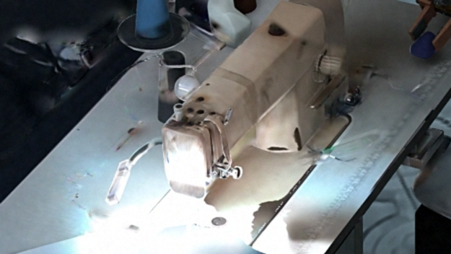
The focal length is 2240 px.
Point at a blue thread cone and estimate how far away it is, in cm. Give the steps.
Location: (149, 17)
Opposite edges: (135, 22), (171, 22)
Apparent size = 171 − 135 = 36 px
Physical size ≈ 5.9 cm
Distance = focal length × physical size ÷ apparent size = 2240 × 5.9 ÷ 36 = 367.1 cm
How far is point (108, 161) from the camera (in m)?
3.658
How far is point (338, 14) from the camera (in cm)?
366.7
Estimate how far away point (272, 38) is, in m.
3.538
